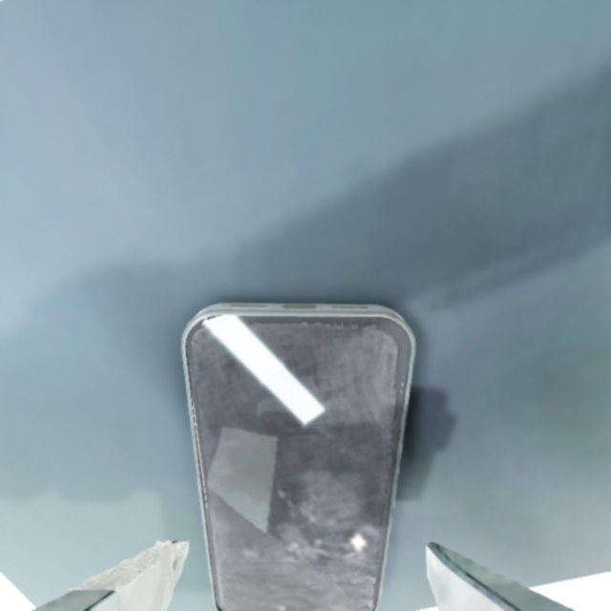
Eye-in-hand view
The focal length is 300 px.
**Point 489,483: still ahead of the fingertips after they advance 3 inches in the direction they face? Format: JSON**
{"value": false}

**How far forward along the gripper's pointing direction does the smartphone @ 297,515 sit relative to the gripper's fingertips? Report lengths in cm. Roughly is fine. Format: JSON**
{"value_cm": 2}

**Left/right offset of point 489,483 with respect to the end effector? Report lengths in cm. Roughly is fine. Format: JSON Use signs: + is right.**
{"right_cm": 9}

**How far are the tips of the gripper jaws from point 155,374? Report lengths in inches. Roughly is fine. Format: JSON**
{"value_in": 3}

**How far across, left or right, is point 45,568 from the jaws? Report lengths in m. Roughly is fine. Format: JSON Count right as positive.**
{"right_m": -0.13}

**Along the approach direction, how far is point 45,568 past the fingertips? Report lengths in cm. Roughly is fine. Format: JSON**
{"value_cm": 5}

